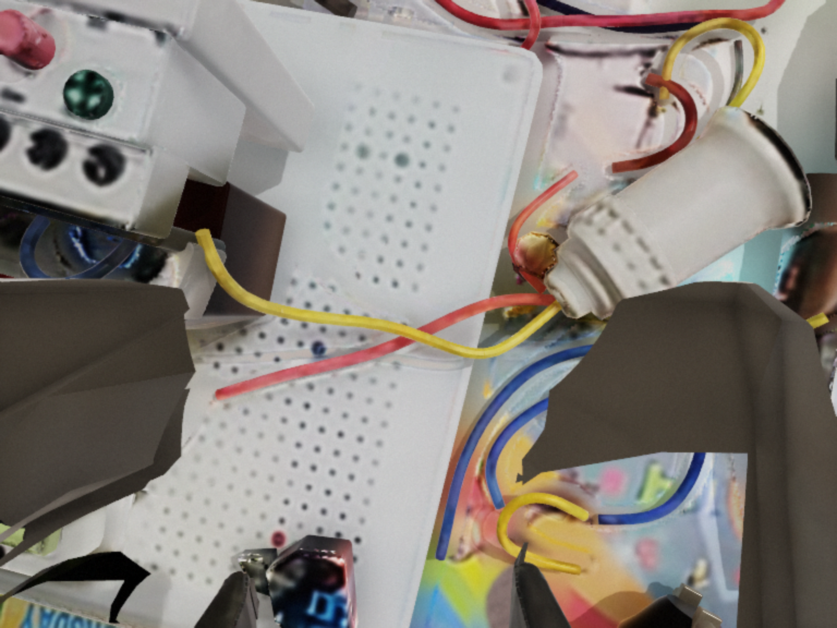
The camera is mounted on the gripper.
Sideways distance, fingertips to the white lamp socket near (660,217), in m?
right: 0.069

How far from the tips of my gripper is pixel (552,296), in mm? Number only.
96

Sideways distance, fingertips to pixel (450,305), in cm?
right: 1.6

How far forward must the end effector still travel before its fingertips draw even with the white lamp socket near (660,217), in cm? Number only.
8.0

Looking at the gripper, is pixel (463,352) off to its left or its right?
right

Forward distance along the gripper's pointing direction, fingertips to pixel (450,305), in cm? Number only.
8.5

